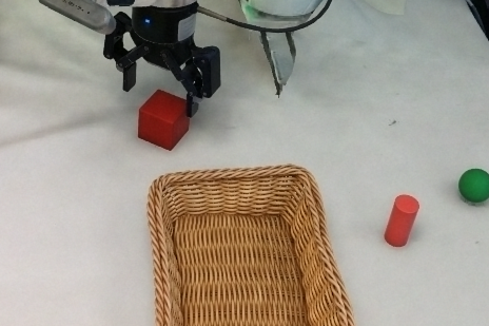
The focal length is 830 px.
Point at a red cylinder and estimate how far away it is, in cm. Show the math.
Position in the image: (396, 233)
Edges: (393, 246), (409, 195)
Apparent span = √((409 − 393)² + (246 − 195)²) = 53 px
Physical span ≈ 6.6 cm
Depth = focal length × physical span ÷ apparent span = 830 × 6.6 ÷ 53 = 103.4 cm
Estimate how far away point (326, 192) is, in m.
1.045
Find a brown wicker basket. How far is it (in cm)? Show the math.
Position in the image: (257, 315)
Edges: (154, 282), (341, 277)
Apparent span = √((341 − 154)² + (282 − 277)²) = 187 px
Physical span ≈ 19.2 cm
Depth = focal length × physical span ÷ apparent span = 830 × 19.2 ÷ 187 = 85.2 cm
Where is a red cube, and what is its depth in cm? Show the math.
Position in the image: (168, 116)
Edges: (153, 144), (174, 94)
Apparent span = √((174 − 153)² + (144 − 94)²) = 54 px
Physical span ≈ 6.9 cm
Depth = focal length × physical span ÷ apparent span = 830 × 6.9 ÷ 54 = 106.1 cm
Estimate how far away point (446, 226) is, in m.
1.025
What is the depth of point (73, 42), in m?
1.215
